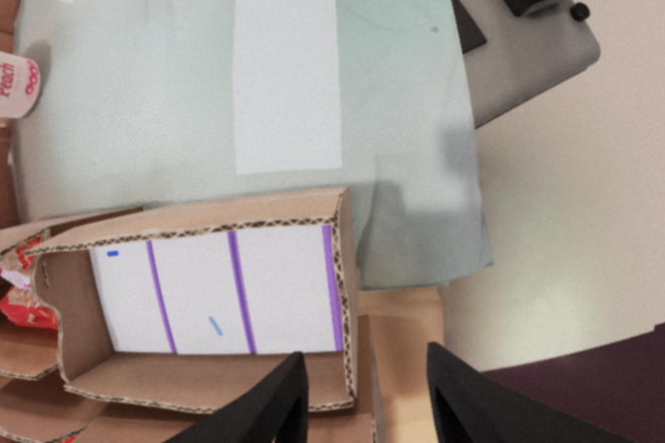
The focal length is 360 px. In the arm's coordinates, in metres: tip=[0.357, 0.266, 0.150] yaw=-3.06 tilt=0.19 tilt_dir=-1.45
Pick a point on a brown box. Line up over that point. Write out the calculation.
Brown box: pixel (238, 373)
Spot straight below the gripper: (362, 236)
Error right in the image: about -0.083 m
Error up in the image: about -0.054 m
Image right, in the arm's axes = (cos(yaw), sin(yaw)) = (cos(-3.06), sin(-3.06)) = (-0.997, -0.082)
Image up, in the arm's axes = (-sin(yaw), cos(yaw)) = (0.082, -0.997)
Move = error right * image right + error up * image up = -0.083 * (-0.997, -0.082) + (-0.054) * (0.082, -0.997) = (0.078, 0.061) m
Goal = tip + move = (0.357, 0.266) + (0.078, 0.061) = (0.435, 0.327) m
Distance to move = sqrt(0.078^2 + 0.061^2) = 0.099 m
Lined up to begin with (within 0.02 m)? 0.099 >= 0.02, so no
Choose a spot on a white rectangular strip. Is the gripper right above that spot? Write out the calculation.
White rectangular strip: pixel (304, 70)
Spot straight below the gripper: (362, 236)
Error right in the image: about -0.044 m
Error up in the image: about 0.167 m
Image right, in the arm's axes = (cos(yaw), sin(yaw)) = (cos(-3.06), sin(-3.06)) = (-0.997, -0.082)
Image up, in the arm's axes = (-sin(yaw), cos(yaw)) = (0.082, -0.997)
Move = error right * image right + error up * image up = -0.044 * (-0.997, -0.082) + 0.167 * (0.082, -0.997) = (0.058, -0.163) m
Goal = tip + move = (0.357, 0.266) + (0.058, -0.163) = (0.415, 0.103) m
Distance to move = sqrt(0.058^2 + (-0.163)^2) = 0.173 m
Lined up (within 0.02 m)? 0.173 >= 0.02, so no
